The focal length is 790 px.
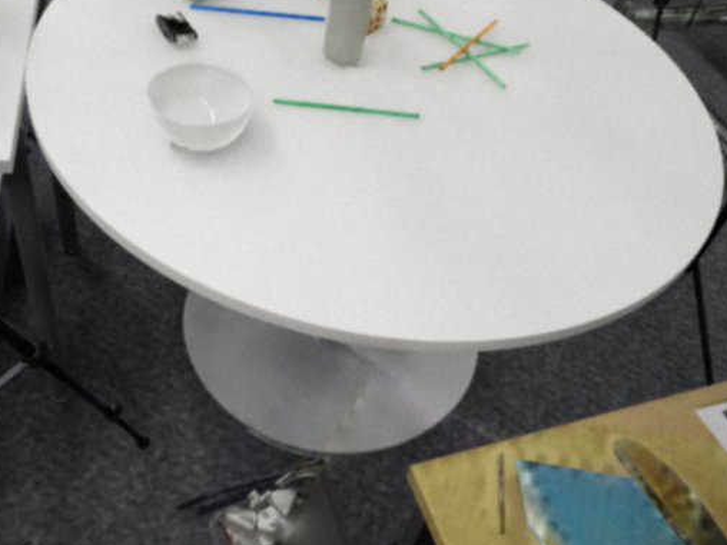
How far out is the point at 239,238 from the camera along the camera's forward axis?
1.06 meters

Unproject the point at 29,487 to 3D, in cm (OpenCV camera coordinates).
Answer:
(-64.6, 41.4, 154.2)

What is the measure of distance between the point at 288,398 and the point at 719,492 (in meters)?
1.01

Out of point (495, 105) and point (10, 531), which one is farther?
point (10, 531)

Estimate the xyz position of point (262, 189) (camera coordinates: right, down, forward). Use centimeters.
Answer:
(-14.5, -11.9, 113.0)

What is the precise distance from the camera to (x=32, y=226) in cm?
128.4

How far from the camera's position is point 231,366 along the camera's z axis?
70.22 inches

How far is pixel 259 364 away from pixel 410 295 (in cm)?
83.3

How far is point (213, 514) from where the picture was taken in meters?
1.57

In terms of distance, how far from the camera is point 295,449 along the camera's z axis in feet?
5.54

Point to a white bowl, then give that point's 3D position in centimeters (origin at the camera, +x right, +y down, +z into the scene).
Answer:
(186,110), at (-26.9, -24.7, 119.5)

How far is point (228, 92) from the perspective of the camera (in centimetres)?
119.2

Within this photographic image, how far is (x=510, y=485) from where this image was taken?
88.2cm

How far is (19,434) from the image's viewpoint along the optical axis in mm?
1610

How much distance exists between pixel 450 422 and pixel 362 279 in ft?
2.76

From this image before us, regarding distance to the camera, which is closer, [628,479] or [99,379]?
[628,479]

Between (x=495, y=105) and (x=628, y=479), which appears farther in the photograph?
(x=495, y=105)

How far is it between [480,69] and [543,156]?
0.24m
